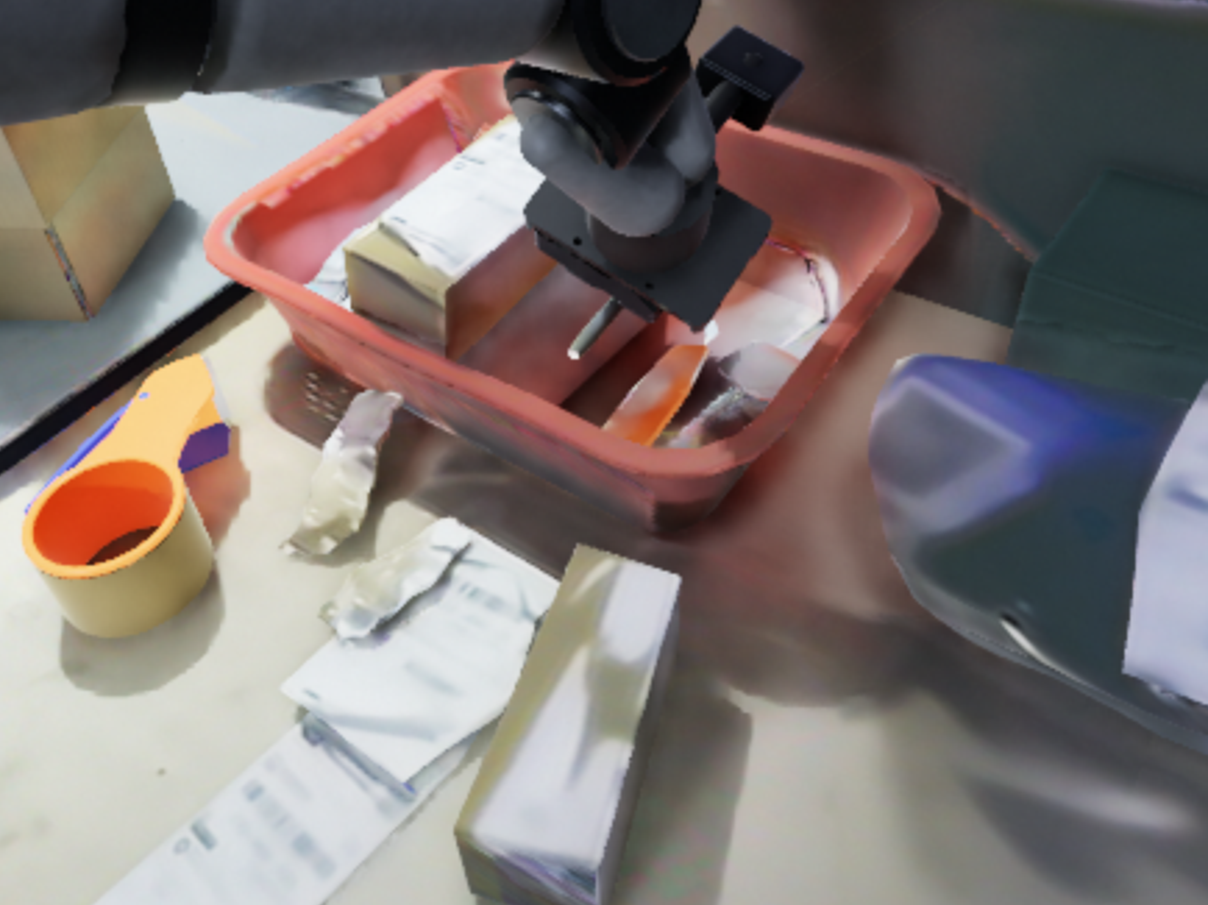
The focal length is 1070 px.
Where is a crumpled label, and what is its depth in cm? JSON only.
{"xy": [410, 655], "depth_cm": 52.4}
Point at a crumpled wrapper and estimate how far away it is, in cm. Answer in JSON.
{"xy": [346, 466], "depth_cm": 60.5}
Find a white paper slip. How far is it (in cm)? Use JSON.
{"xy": [271, 861], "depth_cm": 46.0}
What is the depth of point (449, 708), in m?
0.500
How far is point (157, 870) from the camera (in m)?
0.461
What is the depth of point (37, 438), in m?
0.649
